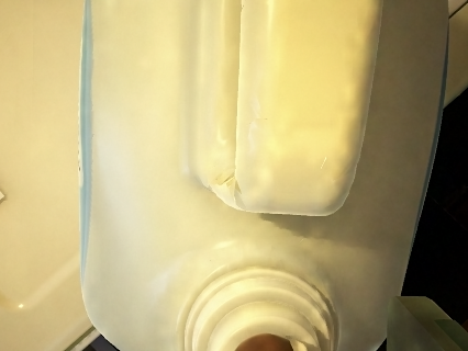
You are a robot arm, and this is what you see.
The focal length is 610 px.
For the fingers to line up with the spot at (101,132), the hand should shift 1.3 in to the left.
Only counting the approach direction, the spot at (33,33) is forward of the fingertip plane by 12.5 in.
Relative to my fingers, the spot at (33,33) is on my left.
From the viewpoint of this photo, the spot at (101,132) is 9.8 in away.
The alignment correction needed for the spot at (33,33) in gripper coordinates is 4.0 in to the left and 2.7 in up.
